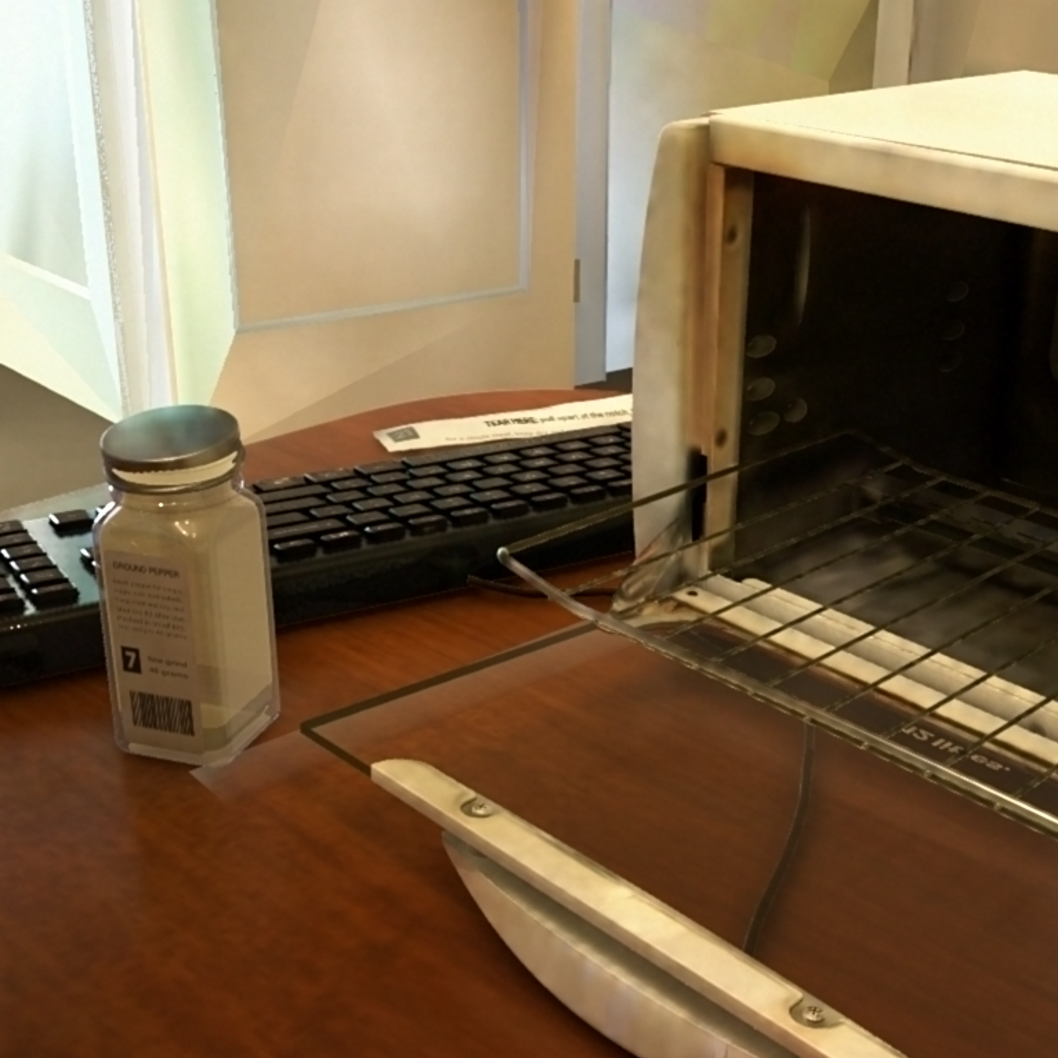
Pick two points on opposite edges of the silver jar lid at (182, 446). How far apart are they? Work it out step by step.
Real span ≈ 4.1 cm
Opposite edges: (103, 460), (240, 437)
Apparent span = √((240 - 103)² + (460 - 437)²) = 139 px
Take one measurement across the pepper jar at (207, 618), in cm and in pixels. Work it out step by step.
Real span ≈ 5.4 cm
Opposite edges: (103, 631), (273, 611)
Apparent span = √((273 - 103)² + (631 - 611)²) = 171 px
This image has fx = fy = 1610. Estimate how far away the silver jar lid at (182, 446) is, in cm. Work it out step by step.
Distance = focal length × real span / apparent span = 1610 × 4.1 / 139 = 47.5 cm
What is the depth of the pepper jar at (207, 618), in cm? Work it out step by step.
Distance = focal length × real span / apparent span = 1610 × 5.4 / 171 = 50.8 cm
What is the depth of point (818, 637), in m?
0.574
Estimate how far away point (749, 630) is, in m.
0.574
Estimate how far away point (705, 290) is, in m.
0.566
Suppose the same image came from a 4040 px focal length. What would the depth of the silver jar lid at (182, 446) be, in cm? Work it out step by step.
Distance = focal length × real span / apparent span = 4040 × 4.1 / 139 = 119.2 cm
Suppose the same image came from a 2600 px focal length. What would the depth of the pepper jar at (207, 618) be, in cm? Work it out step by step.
Distance = focal length × real span / apparent span = 2600 × 5.4 / 171 = 82.1 cm
